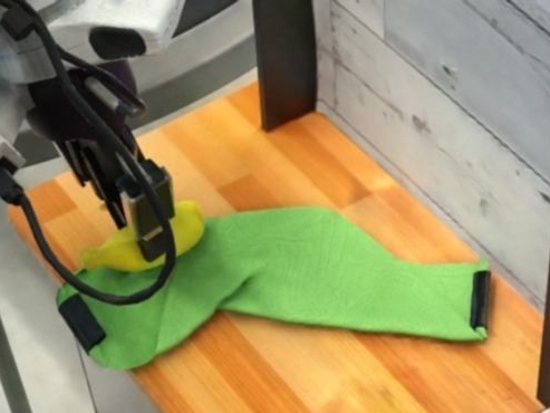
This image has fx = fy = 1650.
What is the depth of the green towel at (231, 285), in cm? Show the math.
Actual size ≈ 29.8 cm
Edge pixels: (55, 300), (487, 265)
Apparent size = √((487 − 55)² + (300 − 265)²) = 433 px
Depth = focal length × actual size ÷ apparent size = 1650 × 29.8 ÷ 433 = 113.6 cm
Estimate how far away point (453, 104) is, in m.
1.087
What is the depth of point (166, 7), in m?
0.961
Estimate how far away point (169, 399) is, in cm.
108.6
